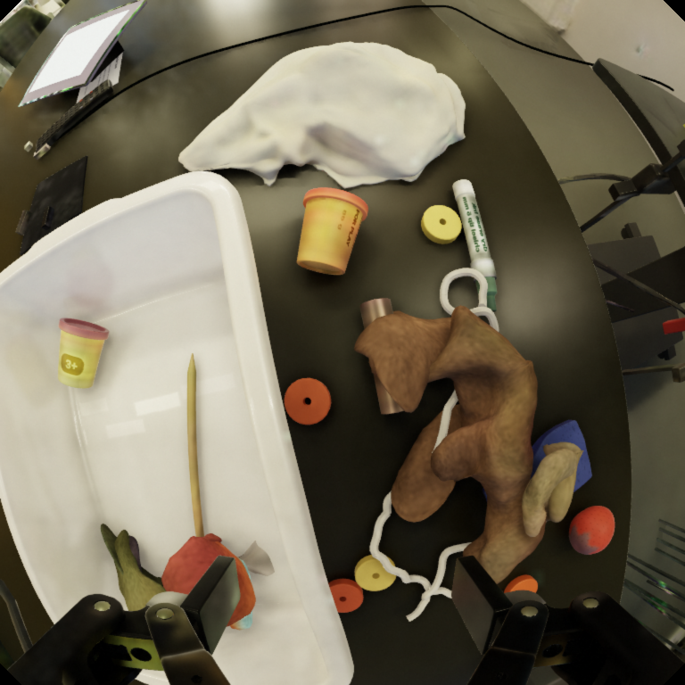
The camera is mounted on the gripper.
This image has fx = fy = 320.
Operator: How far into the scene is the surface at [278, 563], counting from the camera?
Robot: Roughly 0.230 m.
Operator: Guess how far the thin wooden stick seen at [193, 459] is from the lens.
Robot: Roughly 0.235 m.
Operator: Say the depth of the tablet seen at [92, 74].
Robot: Roughly 0.270 m.
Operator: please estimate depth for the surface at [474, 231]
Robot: Roughly 0.249 m.
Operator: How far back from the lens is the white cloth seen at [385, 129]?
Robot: Roughly 0.242 m.
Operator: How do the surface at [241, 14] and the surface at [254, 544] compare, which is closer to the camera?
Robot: The surface at [254, 544].
